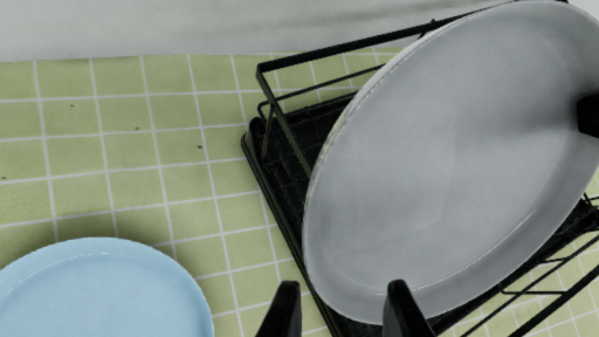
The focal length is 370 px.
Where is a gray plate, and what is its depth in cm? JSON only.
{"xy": [484, 187], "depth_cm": 21.8}
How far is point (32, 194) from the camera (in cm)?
33.0
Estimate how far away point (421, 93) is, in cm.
16.3
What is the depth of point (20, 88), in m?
0.346
